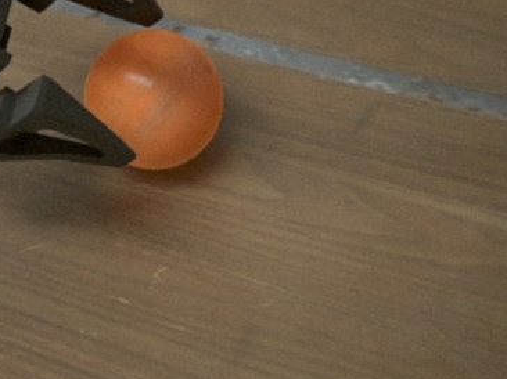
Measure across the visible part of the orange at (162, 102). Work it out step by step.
True span: about 7.4 cm
Edge pixels: (115, 40), (199, 151)
Apparent span = sqrt((199 - 115)^2 + (151 - 40)^2) = 139 px
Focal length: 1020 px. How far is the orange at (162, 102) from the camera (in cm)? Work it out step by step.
Depth = focal length * true span / apparent span = 1020 * 7.4 / 139 = 54.3 cm
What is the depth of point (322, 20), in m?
0.628
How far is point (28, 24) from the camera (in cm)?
66.9
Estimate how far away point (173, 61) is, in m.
0.517
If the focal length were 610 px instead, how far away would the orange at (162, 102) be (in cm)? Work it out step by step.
Depth = focal length * true span / apparent span = 610 * 7.4 / 139 = 32.5 cm
